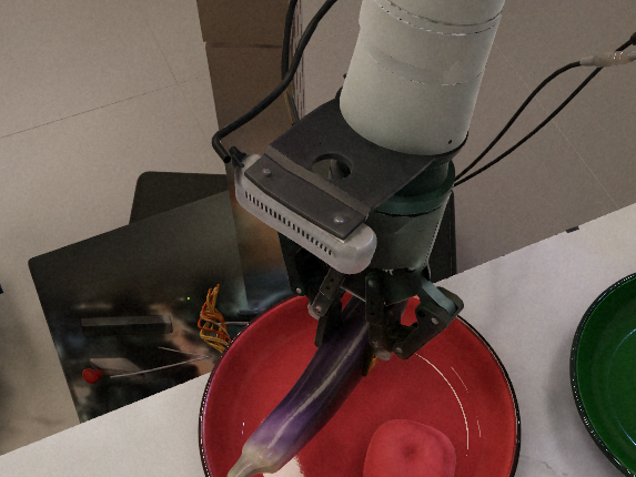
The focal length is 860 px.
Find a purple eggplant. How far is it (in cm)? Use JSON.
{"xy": [344, 341], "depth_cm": 62.2}
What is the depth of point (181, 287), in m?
1.19
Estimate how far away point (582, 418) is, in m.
0.67
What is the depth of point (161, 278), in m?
1.20
